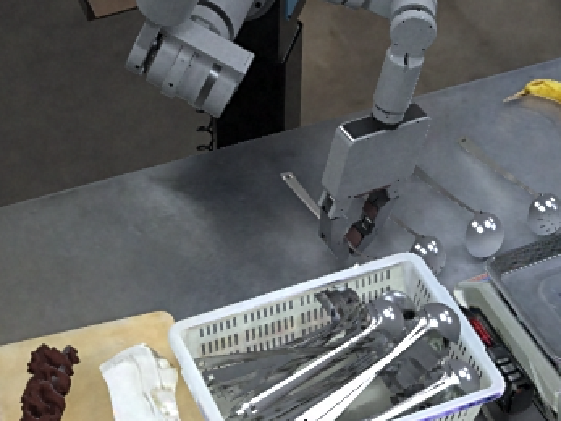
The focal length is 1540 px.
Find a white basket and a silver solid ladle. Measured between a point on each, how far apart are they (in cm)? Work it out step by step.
White basket: pixel (186, 337), depth ≈ 233.5 cm
Silver solid ladle: pixel (490, 229), depth ≈ 252.6 cm
Offset across the image ≈ 52.7 cm
Depth offset = 252.6 − 233.5 = 19.1 cm
Distance = √(offset across the image² + depth offset²) = √(52.7² + 19.1²) = 56.1 cm
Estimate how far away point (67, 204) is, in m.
2.649
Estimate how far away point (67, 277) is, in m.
2.544
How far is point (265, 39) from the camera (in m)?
2.718
